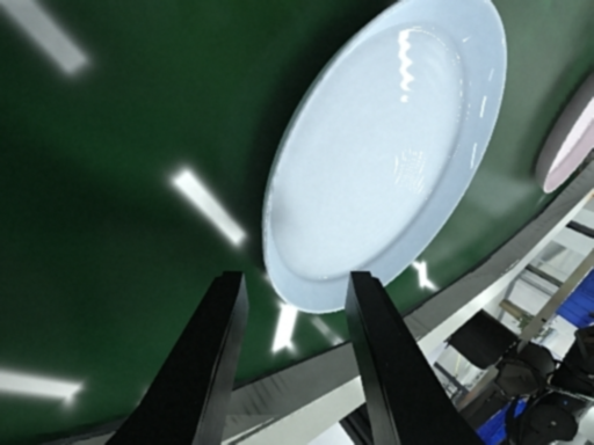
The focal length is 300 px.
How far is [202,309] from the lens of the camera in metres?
0.094

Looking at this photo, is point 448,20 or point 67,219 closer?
point 67,219

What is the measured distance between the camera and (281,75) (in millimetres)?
115

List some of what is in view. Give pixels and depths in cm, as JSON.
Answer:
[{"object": "pale pink plate", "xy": [562, 163], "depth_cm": 43.8}, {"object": "light blue plate", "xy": [435, 86], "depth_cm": 17.0}]

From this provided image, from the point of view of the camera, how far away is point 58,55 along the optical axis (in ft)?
0.251

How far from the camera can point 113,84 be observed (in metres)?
0.086

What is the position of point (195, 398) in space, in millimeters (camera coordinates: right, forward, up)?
(-23, 69, -40)

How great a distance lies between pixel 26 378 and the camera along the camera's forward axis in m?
0.116

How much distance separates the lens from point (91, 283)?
0.112m

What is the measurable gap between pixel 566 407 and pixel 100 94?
705mm

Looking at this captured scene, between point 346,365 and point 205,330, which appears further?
point 346,365

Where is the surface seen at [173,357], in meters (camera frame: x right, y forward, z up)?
(-0.032, 0.079, -0.035)

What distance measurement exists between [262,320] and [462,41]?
0.192 metres

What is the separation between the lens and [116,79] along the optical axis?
0.282ft

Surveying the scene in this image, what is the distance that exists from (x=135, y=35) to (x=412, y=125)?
14.4cm

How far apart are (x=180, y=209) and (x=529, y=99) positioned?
0.309 meters

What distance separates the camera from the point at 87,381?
0.442 feet
